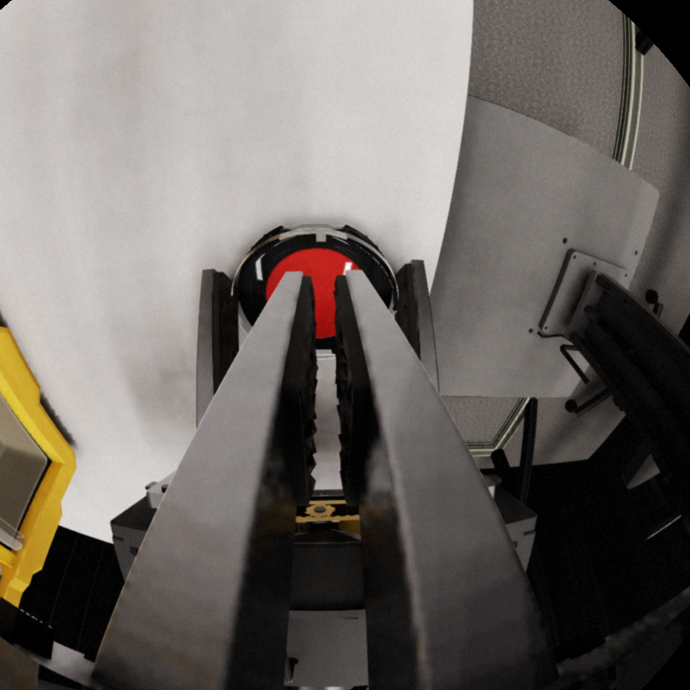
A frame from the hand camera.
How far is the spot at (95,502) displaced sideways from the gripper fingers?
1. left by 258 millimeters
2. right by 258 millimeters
1. left by 258 millimeters
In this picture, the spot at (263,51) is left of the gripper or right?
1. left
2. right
1. left
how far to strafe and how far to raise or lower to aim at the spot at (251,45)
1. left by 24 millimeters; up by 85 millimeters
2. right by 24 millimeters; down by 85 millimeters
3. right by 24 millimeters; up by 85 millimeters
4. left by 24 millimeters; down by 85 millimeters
1. left by 24 millimeters; up by 85 millimeters
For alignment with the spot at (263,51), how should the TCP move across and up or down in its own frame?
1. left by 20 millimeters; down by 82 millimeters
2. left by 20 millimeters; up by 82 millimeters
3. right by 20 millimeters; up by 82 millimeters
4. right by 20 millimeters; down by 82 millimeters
2. left by 20 millimeters; up by 82 millimeters
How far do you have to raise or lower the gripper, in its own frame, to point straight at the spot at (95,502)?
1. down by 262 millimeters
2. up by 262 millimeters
1. down by 262 millimeters
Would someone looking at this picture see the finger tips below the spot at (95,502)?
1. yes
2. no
2. no
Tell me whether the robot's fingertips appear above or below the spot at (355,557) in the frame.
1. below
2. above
2. above
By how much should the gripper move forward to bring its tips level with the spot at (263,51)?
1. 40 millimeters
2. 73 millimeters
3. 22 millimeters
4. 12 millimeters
1. 40 millimeters
